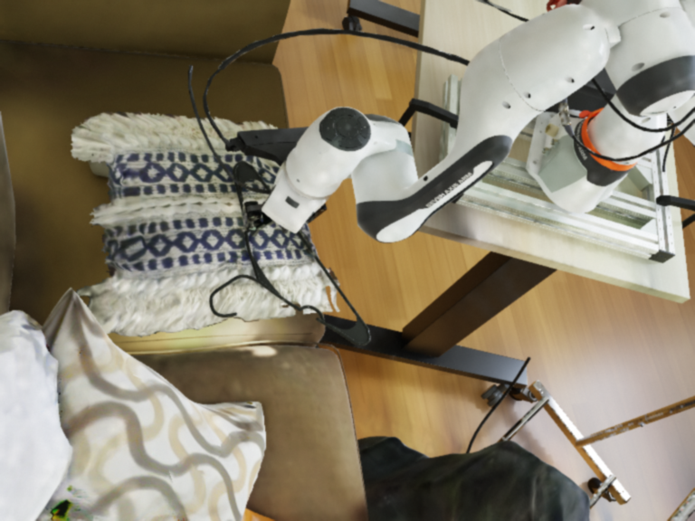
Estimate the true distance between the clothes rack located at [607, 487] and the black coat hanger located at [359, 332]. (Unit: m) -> approx. 0.99 m
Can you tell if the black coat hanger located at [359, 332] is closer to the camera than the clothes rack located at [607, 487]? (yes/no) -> yes
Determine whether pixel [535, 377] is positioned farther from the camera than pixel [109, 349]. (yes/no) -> yes
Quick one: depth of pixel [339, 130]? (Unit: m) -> approx. 1.13 m
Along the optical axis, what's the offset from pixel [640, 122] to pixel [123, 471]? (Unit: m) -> approx. -0.22 m
